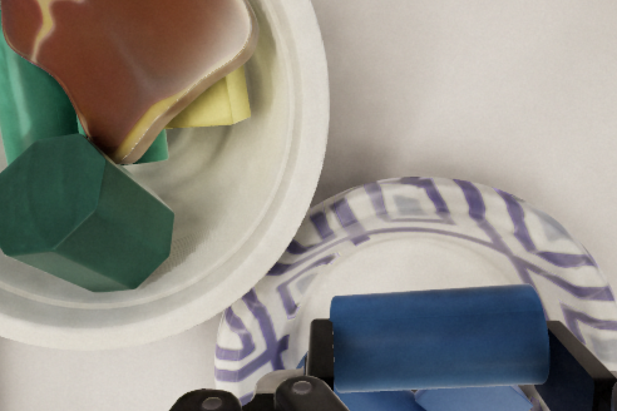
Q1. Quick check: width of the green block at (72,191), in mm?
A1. approx. 38 millimeters

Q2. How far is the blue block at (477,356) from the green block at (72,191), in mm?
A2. approx. 122 millimeters

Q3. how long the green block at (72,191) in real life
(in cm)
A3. approx. 5.4 centimeters

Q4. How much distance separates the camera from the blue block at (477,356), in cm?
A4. approx. 14.8 centimeters

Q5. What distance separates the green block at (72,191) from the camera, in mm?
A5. approx. 153 millimeters

